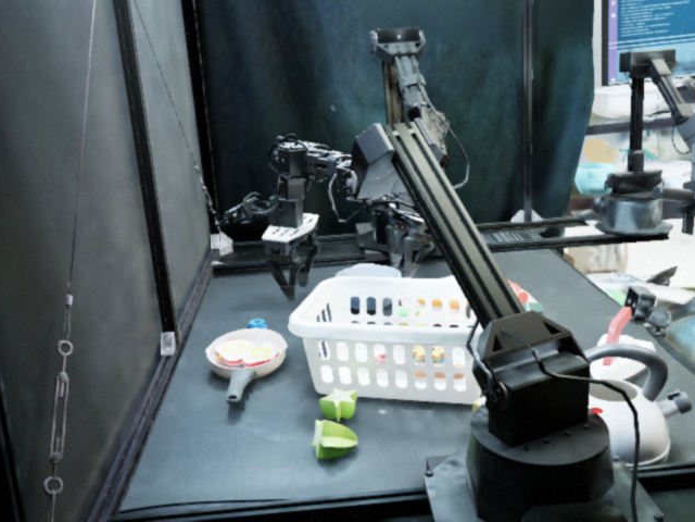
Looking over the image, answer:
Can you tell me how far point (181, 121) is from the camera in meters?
1.422

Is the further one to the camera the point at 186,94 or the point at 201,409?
the point at 186,94

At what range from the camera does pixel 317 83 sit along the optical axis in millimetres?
1616

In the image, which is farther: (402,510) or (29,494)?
(402,510)

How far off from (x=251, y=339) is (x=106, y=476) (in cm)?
34.2

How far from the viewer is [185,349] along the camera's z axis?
44.49 inches

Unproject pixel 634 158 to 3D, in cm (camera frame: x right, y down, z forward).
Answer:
(62.3, -22.2, 151.6)

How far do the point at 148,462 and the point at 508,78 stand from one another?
1.199 metres

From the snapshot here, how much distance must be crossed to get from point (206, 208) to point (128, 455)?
0.927 m

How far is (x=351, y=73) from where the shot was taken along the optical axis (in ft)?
5.446

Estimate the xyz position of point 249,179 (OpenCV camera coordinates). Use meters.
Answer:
(-0.231, -0.190, 1.647)

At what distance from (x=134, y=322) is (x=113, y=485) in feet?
0.811

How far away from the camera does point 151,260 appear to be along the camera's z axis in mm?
1068

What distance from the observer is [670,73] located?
1.389 metres

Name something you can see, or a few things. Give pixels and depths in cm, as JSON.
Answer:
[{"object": "white basket", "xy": [363, 339], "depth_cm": 87.0}, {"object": "frying pan", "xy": [248, 374], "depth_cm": 96.8}]

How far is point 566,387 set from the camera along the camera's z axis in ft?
2.043

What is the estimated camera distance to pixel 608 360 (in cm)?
91.8
